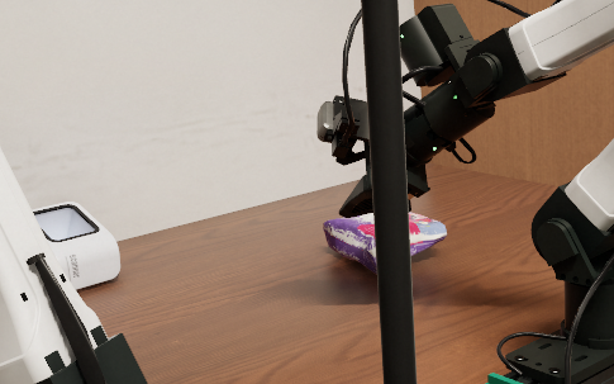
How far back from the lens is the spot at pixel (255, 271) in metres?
1.2 m.

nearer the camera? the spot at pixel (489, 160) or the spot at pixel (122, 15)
The spot at pixel (122, 15).

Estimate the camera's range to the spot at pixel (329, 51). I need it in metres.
1.6 m.

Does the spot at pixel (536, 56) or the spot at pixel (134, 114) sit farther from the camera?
The spot at pixel (134, 114).

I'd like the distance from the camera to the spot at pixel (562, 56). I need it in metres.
0.8 m.

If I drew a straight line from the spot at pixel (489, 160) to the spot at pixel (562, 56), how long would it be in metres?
0.9 m.

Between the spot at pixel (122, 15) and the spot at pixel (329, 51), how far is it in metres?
0.4 m.

